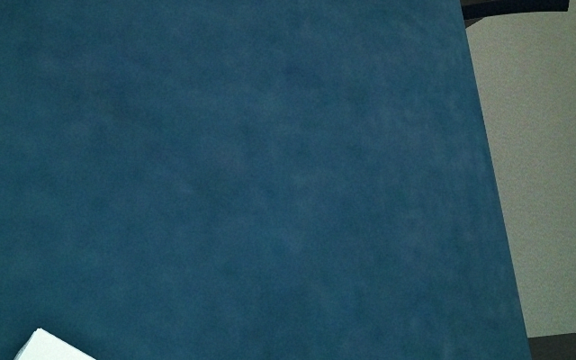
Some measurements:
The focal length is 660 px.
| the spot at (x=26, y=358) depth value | 0.22 m |
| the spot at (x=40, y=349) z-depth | 0.22 m |
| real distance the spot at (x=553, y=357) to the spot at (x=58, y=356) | 0.39 m |
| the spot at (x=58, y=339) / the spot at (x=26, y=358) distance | 0.01 m |
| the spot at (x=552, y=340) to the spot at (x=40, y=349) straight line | 0.40 m |
